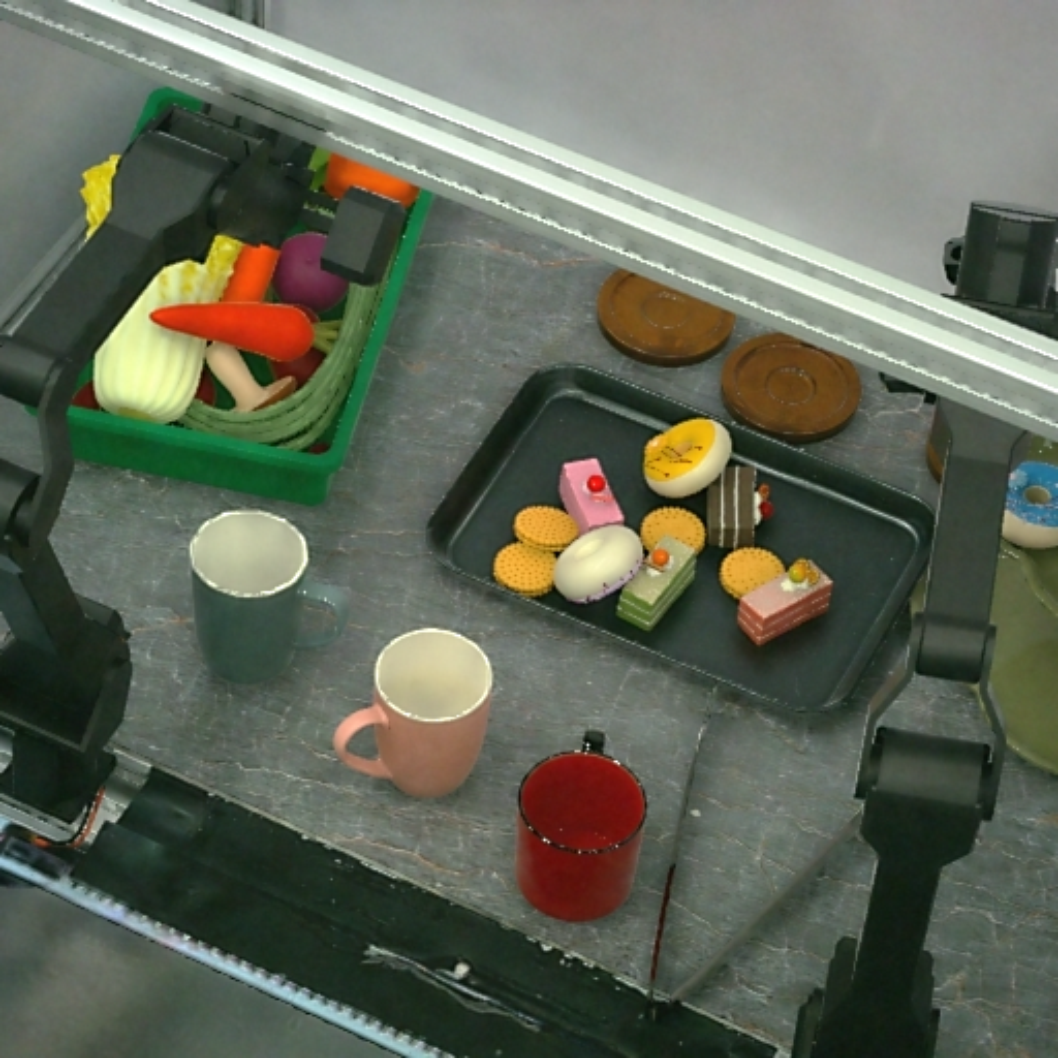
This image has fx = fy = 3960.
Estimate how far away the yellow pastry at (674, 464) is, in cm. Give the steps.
True size ≈ 7.1 cm
Edge pixels: (645, 479), (729, 437)
Size in pixels = √((729 − 645)² + (479 − 437)²) = 94 px
Distance from the camera = focal length × true size ÷ size in pixels = 3960 × 7.1 ÷ 94 = 299.1 cm
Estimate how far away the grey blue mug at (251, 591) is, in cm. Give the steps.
True size ≈ 12.0 cm
Edge pixels: (208, 520), (292, 658)
Size in pixels = √((292 − 208)² + (658 − 520)²) = 162 px
Distance from the camera = focal length × true size ÷ size in pixels = 3960 × 12.0 ÷ 162 = 293.3 cm
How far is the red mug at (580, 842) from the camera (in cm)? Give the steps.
True size ≈ 13.2 cm
Edge pixels: (578, 921), (585, 729)
Size in pixels = √((585 − 578)² + (921 − 729)²) = 192 px
Distance from the camera = focal length × true size ÷ size in pixels = 3960 × 13.2 ÷ 192 = 272.2 cm
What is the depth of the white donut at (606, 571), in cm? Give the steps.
True size ≈ 7.1 cm
Edge pixels: (556, 585), (642, 542)
Size in pixels = √((642 − 556)² + (585 − 542)²) = 96 px
Distance from the camera = focal length × true size ÷ size in pixels = 3960 × 7.1 ÷ 96 = 292.9 cm
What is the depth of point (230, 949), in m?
2.70
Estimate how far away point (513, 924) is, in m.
2.73
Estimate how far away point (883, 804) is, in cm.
233.2
